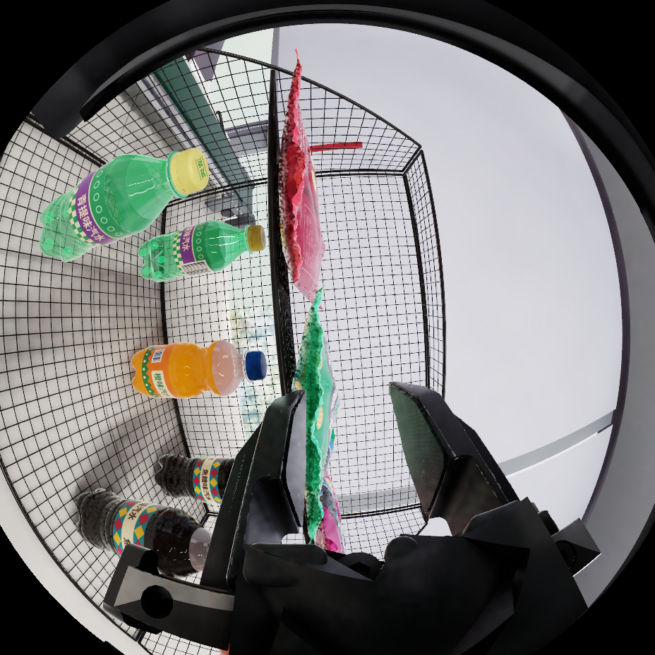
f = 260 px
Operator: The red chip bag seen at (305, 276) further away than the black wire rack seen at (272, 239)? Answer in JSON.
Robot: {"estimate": true}
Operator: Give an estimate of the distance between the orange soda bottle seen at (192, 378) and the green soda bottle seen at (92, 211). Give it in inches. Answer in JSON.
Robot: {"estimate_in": 6.8}
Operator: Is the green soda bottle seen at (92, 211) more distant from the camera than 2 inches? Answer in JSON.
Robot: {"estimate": true}
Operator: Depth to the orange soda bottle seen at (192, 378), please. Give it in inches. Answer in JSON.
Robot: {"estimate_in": 8.7}
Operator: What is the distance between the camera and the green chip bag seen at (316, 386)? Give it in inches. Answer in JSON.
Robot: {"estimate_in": 5.1}
